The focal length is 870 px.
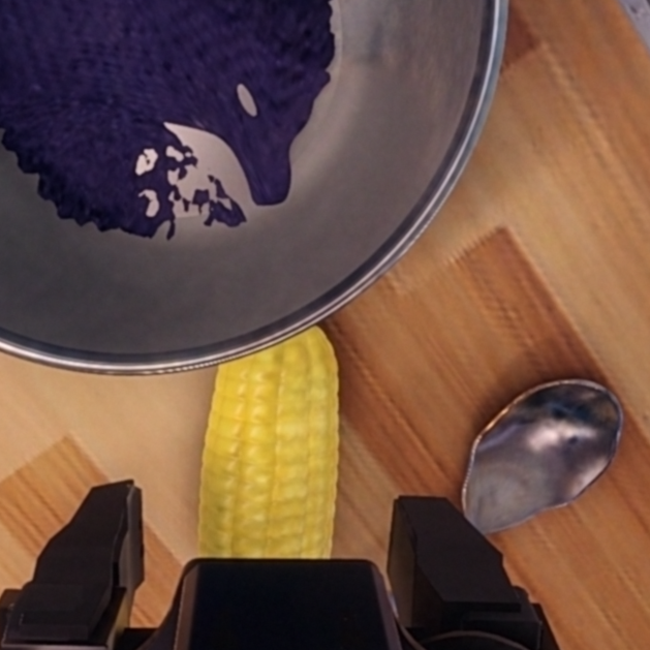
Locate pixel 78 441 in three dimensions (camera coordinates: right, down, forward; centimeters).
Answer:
(-6.2, 2.9, 21.7)

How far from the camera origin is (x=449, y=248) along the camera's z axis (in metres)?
0.211

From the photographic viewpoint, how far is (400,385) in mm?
221

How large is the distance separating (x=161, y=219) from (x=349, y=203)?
0.134 ft

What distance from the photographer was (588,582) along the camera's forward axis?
0.243 m

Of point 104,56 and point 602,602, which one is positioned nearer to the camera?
point 104,56

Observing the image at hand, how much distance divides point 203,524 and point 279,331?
3.10 inches

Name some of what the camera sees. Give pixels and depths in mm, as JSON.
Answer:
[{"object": "blue handled metal spoon", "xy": [521, 445], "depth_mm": 227}]

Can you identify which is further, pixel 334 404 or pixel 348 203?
pixel 334 404

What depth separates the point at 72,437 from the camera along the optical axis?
217 mm

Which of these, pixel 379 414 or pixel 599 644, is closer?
pixel 379 414

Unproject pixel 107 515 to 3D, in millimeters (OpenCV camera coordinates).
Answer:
(-44, 38, 175)

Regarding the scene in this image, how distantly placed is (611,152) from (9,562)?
0.182m

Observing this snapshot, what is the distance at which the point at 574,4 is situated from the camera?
197mm

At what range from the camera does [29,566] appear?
0.227m

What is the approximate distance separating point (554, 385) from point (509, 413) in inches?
0.50

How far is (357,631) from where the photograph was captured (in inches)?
4.34

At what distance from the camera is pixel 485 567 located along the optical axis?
0.162 m
